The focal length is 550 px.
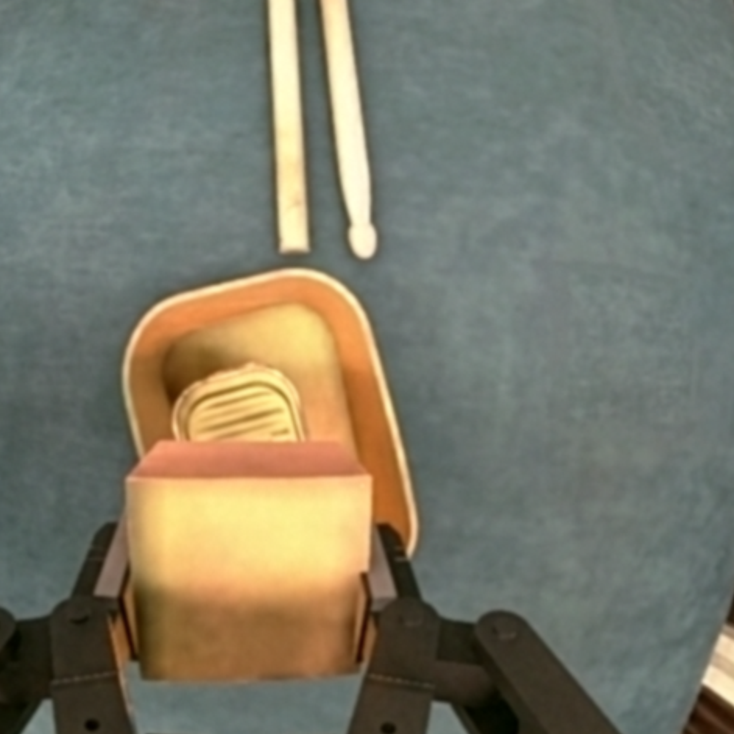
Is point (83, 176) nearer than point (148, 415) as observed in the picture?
No

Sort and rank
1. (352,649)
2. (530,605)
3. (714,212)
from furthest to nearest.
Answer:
(714,212)
(530,605)
(352,649)

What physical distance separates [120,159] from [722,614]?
1.872ft

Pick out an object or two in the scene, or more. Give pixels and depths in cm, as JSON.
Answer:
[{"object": "light orange block", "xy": [267, 530], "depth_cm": 11.0}, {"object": "wooden drumstick", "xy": [282, 108], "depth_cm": 28.0}]

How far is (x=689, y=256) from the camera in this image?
1.169 feet

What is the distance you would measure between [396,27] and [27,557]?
1.324 feet

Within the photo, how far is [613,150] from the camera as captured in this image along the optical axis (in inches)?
13.44

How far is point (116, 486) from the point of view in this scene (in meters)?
0.282

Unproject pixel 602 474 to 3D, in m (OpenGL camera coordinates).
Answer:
(0.159, -0.070, -0.344)

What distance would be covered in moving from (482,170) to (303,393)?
17.3 centimetres

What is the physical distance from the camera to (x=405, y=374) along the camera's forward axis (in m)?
0.313

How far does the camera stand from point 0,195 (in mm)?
262

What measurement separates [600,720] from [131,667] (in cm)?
30.6

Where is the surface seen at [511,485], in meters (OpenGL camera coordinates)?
(0.091, -0.072, -0.330)

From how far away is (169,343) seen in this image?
0.273 m

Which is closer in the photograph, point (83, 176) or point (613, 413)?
point (83, 176)

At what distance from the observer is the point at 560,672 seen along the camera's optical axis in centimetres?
8.9

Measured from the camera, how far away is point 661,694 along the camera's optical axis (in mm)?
372
